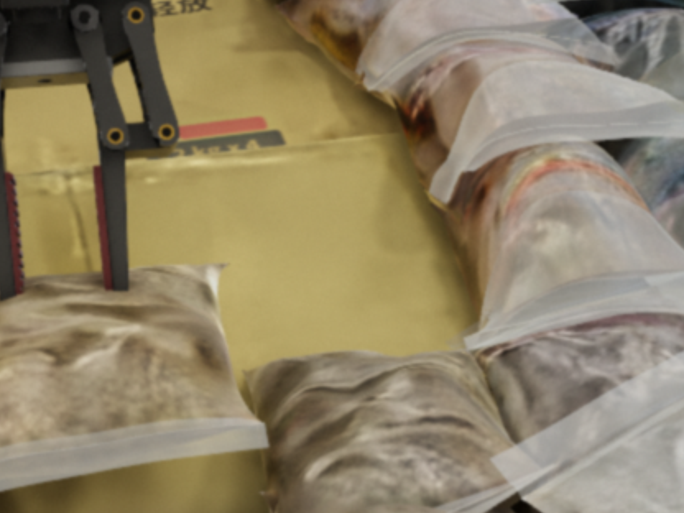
Input: What's the depth of the surface at x=418, y=242 in this frame? Report lengths in millimetres. Leave out the unit.
Output: 712
Input: What's the depth of the surface at x=293, y=359 in this frame? Report lengths in millimetres. Leave out the unit.
Output: 592
Input: What's the depth of the surface at x=540, y=495 in this frame? Report lengths in millimetres. Leave out the unit.
Output: 495
